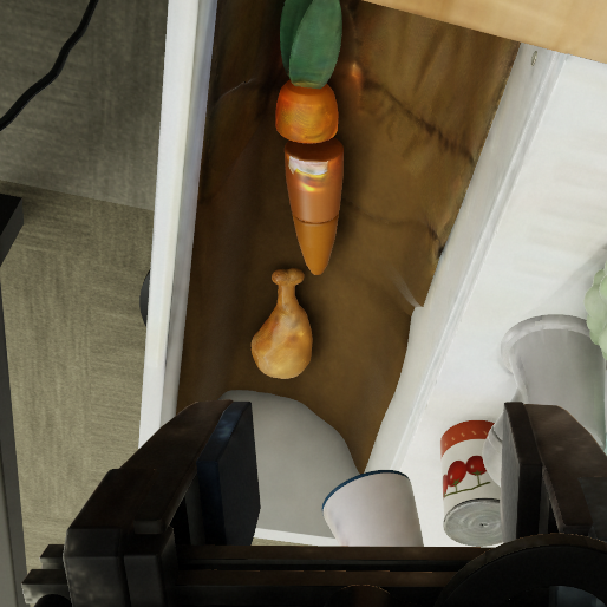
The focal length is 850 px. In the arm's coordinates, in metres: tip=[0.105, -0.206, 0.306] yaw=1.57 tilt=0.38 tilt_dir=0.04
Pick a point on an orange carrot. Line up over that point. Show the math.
Orange carrot: pixel (321, 23)
Spot straight below the gripper: (390, 3)
Offset right in the image ≈ -0.038 m
Offset up in the image ≈ -0.050 m
Image right, in the arm's axes = (cos(yaw), sin(yaw)) = (cos(1.57), sin(1.57)) = (0.001, 1.000)
Image up, in the arm's axes = (-sin(yaw), cos(yaw)) = (-1.000, 0.001)
Move = offset right × image right + offset up × image up = -0.038 × (0.001, 1.000) + (-0.050) × (-1.000, 0.001) = (0.050, -0.038) m
Goal = tip + move = (0.105, -0.206) + (0.050, -0.038) = (0.155, -0.244) m
Distance to move = √(0.050² + (-0.038)²) = 0.063 m
Lined up before moving (within 0.02 m)? 0.063 ≥ 0.02, so no
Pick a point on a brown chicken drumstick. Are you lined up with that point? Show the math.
Brown chicken drumstick: pixel (292, 331)
Spot straight below the gripper: (390, 3)
Offset right in the image ≈ -0.079 m
Offset up in the image ≈ -0.270 m
Image right, in the arm's axes = (cos(yaw), sin(yaw)) = (cos(1.57), sin(1.57)) = (0.001, 1.000)
Image up, in the arm's axes = (-sin(yaw), cos(yaw)) = (-1.000, 0.001)
Move = offset right × image right + offset up × image up = -0.079 × (0.001, 1.000) + (-0.270) × (-1.000, 0.001) = (0.270, -0.079) m
Goal = tip + move = (0.105, -0.206) + (0.270, -0.079) = (0.375, -0.285) m
Distance to move = √(0.270² + (-0.079)²) = 0.281 m
Lined up (within 0.02 m)? 0.281 ≥ 0.02, so no
